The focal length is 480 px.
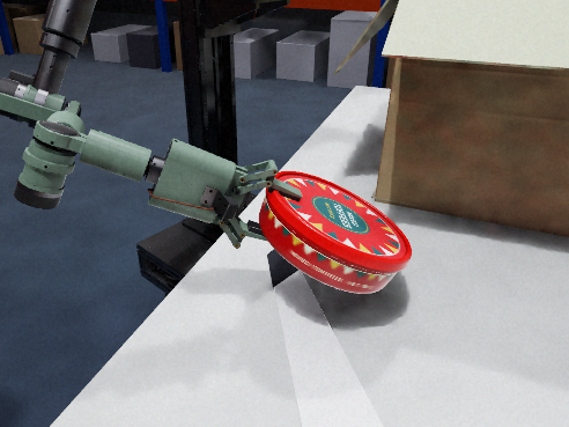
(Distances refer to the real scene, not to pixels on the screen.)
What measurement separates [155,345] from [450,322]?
0.45 meters

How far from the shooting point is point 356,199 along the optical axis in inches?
33.12

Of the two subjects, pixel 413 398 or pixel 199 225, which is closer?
pixel 413 398

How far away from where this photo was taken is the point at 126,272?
2.11 m

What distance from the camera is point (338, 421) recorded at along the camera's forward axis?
605mm

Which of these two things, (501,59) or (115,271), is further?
(115,271)

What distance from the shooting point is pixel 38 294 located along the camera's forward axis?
1.97 metres

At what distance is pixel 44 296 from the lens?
6.436 feet

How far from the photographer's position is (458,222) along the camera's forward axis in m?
1.03

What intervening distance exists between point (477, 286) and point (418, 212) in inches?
10.03

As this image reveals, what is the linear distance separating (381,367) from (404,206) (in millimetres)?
476

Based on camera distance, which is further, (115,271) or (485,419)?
(115,271)

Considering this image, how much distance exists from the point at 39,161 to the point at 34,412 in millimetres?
1230

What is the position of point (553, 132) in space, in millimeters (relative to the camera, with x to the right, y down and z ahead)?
(493, -149, 901)

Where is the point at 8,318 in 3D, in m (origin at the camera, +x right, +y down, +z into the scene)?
(-1.062, 0.404, 1.847)

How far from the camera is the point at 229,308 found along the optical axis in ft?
2.57

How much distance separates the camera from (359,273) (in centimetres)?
65.7
